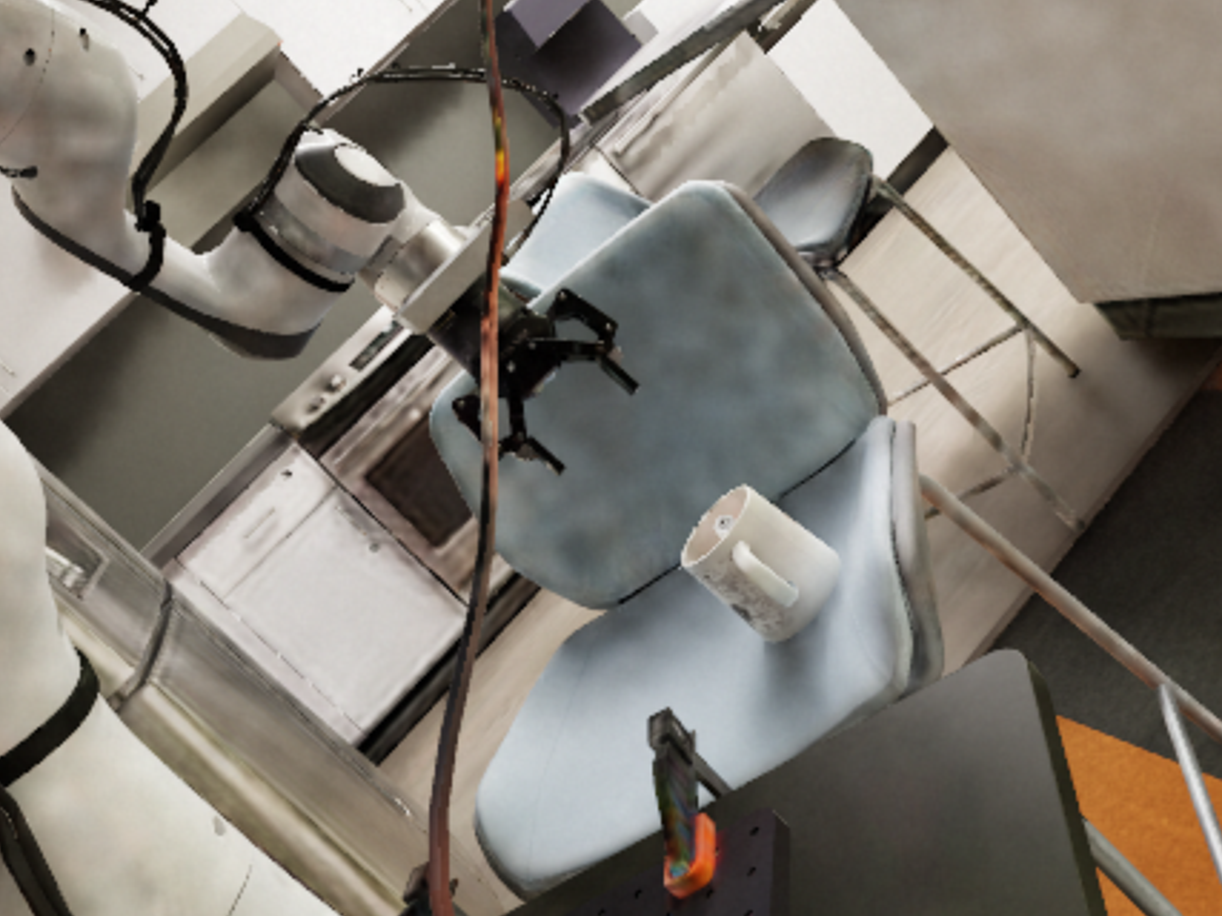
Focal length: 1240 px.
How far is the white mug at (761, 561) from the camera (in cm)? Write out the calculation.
Actual size ≈ 13.6 cm
Endpoints: (706, 512), (818, 613)
Size in the image = √((818 - 706)² + (613 - 512)²) = 151 px
Distance = focal length · actual size / size in the image = 1240 · 13.6 / 151 = 111.7 cm
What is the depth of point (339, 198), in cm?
92.1
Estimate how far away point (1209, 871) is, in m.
1.321
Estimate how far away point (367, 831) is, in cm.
187.8
